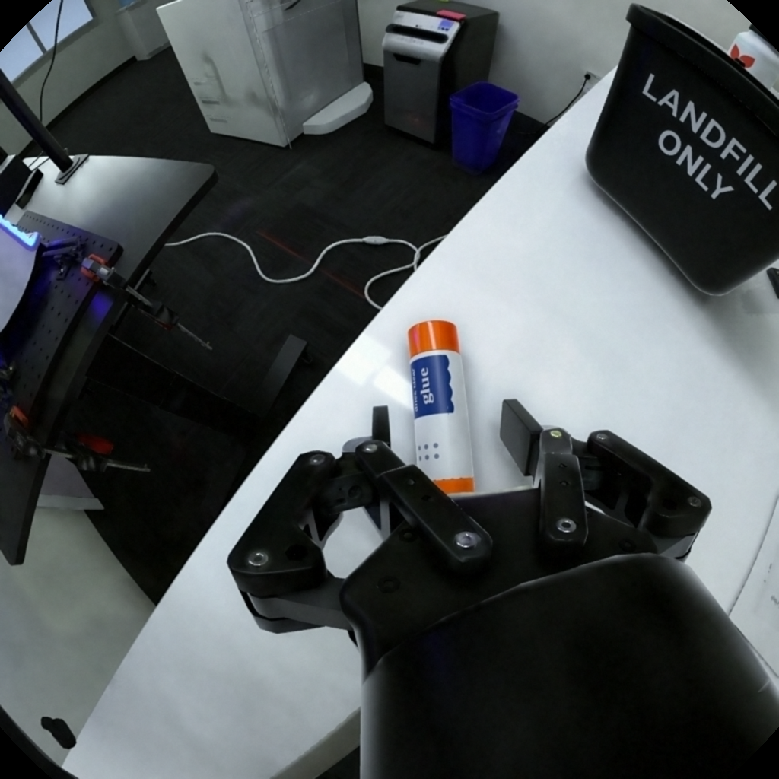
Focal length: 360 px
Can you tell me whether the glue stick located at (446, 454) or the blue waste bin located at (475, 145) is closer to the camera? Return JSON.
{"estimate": "glue stick"}
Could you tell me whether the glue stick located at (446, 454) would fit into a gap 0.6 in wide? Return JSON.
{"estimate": false}
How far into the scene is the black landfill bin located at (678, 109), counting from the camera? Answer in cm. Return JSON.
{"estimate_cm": 11.8}
